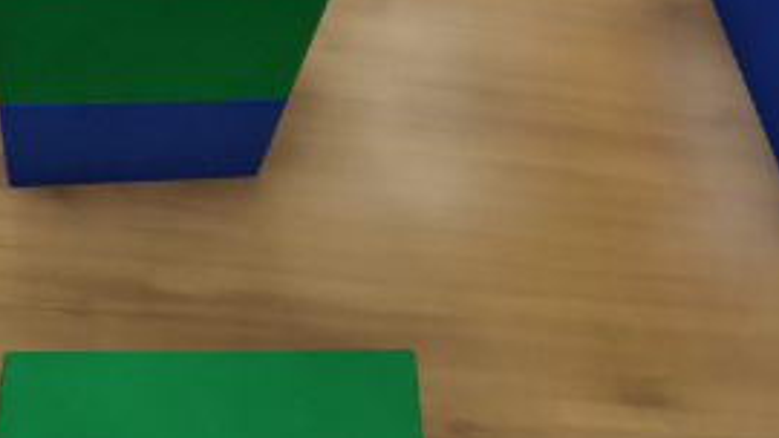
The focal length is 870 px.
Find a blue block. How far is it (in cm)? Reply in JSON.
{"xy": [148, 148], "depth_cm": 20.6}
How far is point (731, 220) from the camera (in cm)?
25.6
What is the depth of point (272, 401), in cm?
12.9
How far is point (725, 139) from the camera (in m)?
0.268
